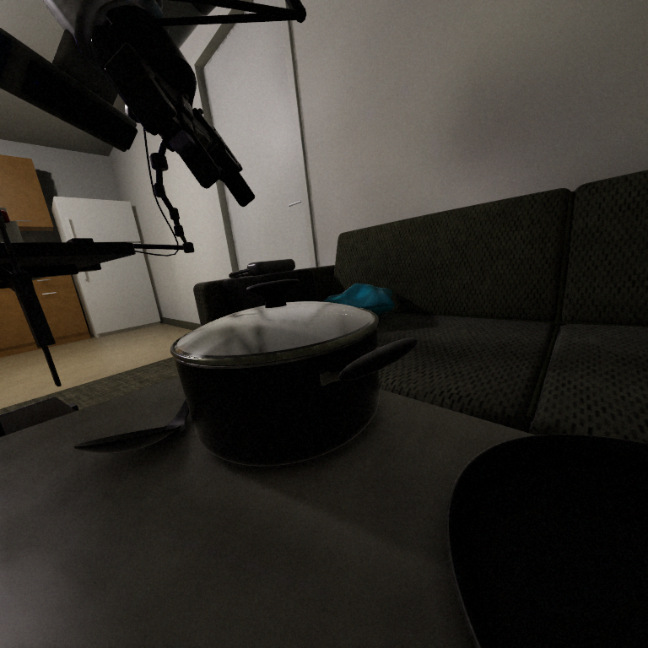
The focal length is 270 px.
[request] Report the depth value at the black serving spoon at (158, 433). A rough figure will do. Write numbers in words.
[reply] twenty-seven centimetres
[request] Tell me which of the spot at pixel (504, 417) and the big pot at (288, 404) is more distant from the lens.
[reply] the spot at pixel (504, 417)
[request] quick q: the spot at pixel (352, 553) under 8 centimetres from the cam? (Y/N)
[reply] N
